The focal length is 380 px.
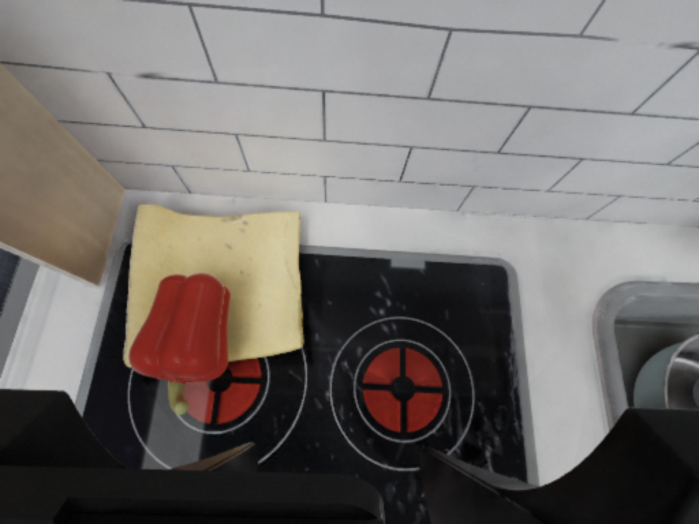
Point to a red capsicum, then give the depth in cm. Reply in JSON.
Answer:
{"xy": [201, 311], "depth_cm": 20.0}

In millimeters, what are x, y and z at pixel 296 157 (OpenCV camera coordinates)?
(-32, -63, 230)

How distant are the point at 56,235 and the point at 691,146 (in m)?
0.350

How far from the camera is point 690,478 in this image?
1.64 inches

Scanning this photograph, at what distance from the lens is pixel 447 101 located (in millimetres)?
181

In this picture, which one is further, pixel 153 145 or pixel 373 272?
pixel 373 272

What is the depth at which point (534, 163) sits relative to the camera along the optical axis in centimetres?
22.4

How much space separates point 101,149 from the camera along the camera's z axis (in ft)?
0.757

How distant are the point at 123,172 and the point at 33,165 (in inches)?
2.52

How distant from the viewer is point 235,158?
0.767 ft

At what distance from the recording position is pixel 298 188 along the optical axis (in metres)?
0.265

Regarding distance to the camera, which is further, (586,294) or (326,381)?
(586,294)

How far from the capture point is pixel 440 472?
0.123 m

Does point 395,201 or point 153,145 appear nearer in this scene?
point 153,145

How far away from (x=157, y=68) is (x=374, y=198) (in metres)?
0.152

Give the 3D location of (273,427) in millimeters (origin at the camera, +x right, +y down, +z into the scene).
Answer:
(-45, 99, 227)

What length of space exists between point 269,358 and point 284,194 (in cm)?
11.5

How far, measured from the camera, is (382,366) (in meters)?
0.242
